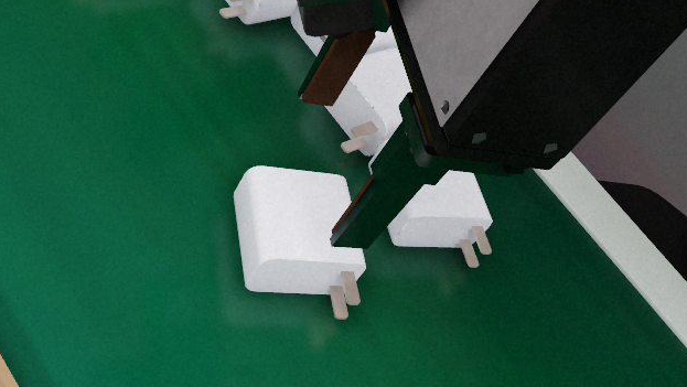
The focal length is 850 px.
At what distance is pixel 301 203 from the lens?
0.386 metres

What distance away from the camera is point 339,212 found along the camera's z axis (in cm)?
39.2

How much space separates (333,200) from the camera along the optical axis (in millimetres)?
395

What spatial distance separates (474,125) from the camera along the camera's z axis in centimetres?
23.9

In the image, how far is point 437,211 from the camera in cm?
42.0

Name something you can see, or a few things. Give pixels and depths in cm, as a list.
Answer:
- white charger (299,204): 38.5 cm

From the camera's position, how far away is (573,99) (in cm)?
23.9

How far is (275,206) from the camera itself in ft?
1.242

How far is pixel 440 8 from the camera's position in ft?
0.831
